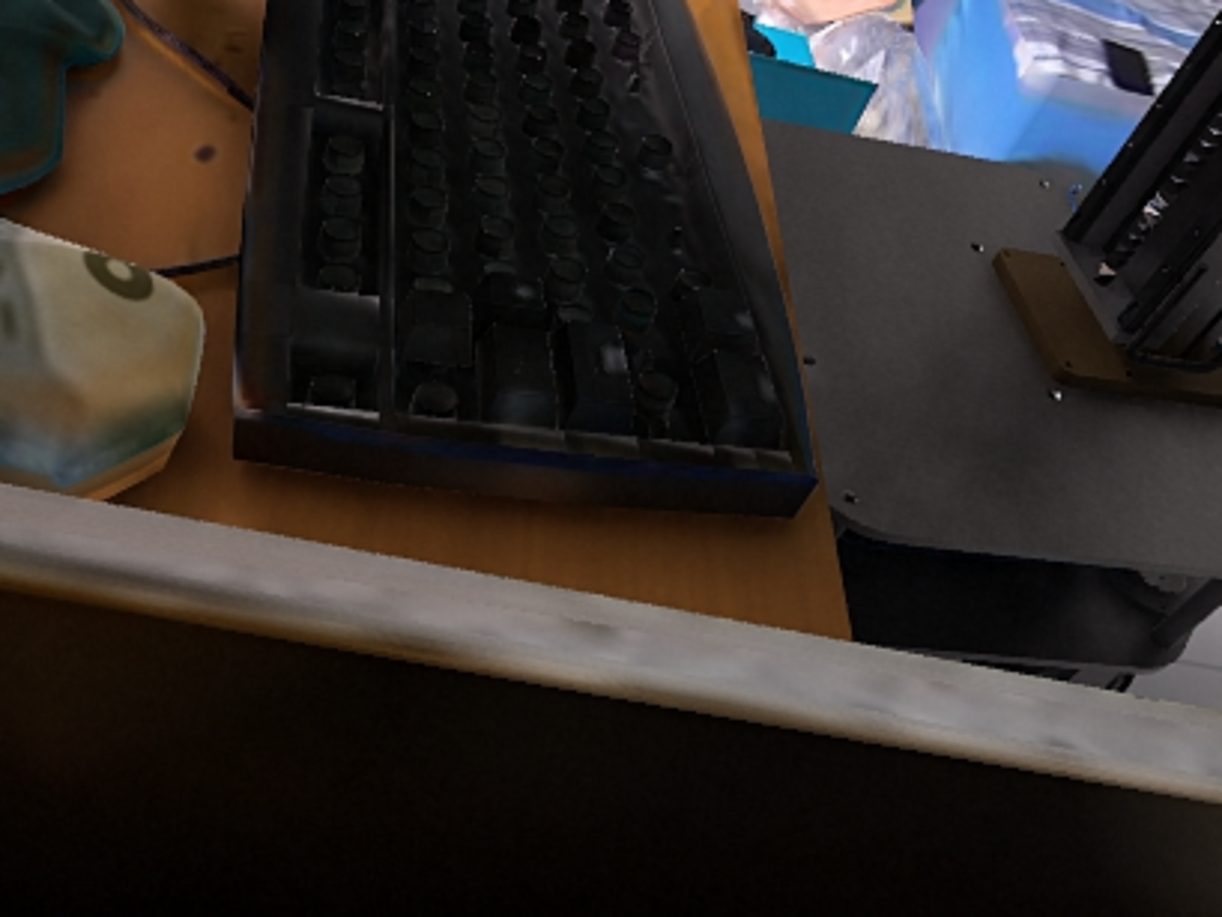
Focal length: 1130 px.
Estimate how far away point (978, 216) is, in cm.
115.2
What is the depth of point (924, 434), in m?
0.89
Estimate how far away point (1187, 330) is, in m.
1.00
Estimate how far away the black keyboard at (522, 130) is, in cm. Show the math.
Physical size ≈ 16.2 cm
Opposite edges: (253, 103), (743, 153)
Apparent size = sqrt((743 - 253)^2 + (153 - 103)^2) = 493 px
Distance = focal length * physical size / apparent size = 1130 * 16.2 / 493 = 37.1 cm
